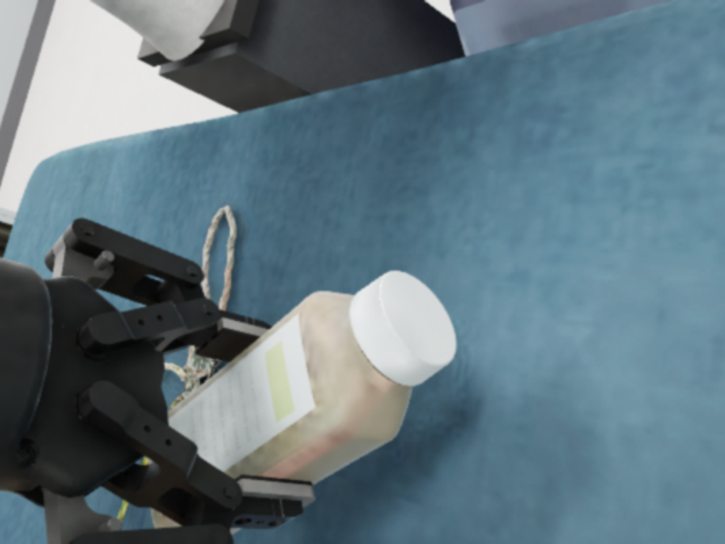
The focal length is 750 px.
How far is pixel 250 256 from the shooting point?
0.503m

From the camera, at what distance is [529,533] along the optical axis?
299 millimetres

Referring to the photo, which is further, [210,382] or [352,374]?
[210,382]

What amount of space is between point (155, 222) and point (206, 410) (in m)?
0.330

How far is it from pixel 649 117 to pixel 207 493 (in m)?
0.227

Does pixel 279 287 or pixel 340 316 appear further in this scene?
pixel 279 287

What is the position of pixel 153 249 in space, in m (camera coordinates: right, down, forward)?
(-0.087, -0.009, 0.313)

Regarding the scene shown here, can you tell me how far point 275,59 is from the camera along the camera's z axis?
24.75 inches

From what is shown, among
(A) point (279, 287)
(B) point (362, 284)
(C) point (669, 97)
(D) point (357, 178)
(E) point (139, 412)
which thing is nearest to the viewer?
(E) point (139, 412)

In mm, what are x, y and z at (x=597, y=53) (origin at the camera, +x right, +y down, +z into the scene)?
(105, -97, 337)

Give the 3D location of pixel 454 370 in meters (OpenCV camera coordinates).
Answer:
(0.043, 0.046, 0.349)

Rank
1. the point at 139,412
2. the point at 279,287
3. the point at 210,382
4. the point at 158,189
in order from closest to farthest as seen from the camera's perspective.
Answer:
1. the point at 139,412
2. the point at 210,382
3. the point at 279,287
4. the point at 158,189

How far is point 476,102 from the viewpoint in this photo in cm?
38.5

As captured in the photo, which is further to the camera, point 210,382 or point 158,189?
point 158,189

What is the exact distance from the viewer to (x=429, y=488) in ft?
1.121

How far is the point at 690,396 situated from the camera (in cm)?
26.7

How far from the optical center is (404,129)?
0.421 m

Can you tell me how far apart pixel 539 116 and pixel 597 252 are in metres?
0.078

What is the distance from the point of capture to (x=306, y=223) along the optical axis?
18.34 inches

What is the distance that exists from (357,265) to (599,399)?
0.548 feet

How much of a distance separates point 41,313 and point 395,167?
0.232 metres

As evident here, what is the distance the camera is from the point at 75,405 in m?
0.250

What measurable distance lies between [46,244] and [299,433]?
0.619 m
